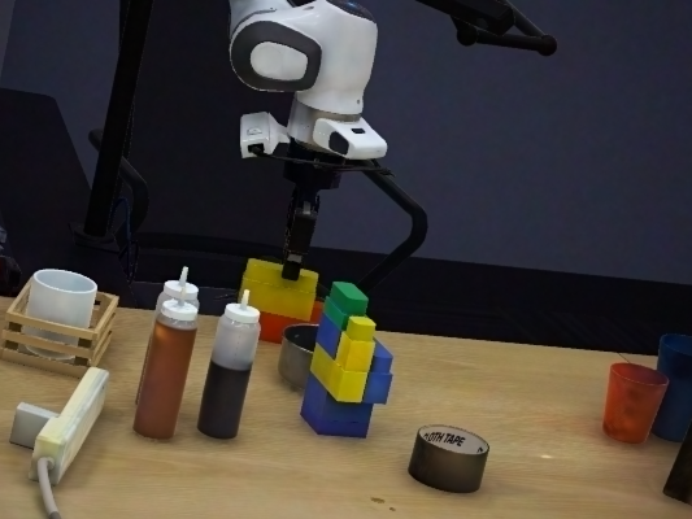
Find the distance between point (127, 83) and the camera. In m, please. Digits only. 3.77
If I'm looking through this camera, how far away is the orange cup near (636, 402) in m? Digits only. 3.48
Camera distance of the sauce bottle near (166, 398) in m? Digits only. 3.14
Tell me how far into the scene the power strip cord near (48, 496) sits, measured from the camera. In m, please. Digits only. 2.89
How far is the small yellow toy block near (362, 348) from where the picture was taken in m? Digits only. 3.24
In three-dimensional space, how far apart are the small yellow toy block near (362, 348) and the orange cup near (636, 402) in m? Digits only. 0.43
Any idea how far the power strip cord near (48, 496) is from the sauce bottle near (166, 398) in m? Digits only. 0.29
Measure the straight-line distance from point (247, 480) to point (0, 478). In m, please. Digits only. 0.30
